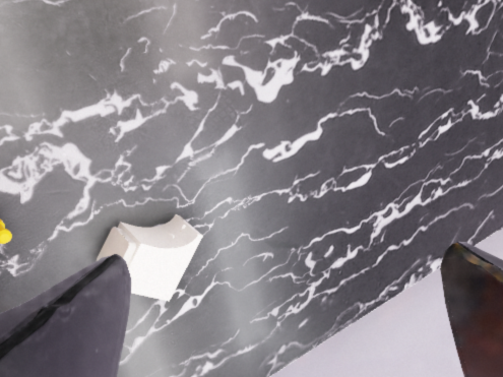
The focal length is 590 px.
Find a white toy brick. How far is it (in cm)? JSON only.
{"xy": [163, 254], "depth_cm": 36.0}
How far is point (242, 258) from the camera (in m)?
0.45
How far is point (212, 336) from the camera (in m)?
0.46
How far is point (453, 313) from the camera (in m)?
0.14
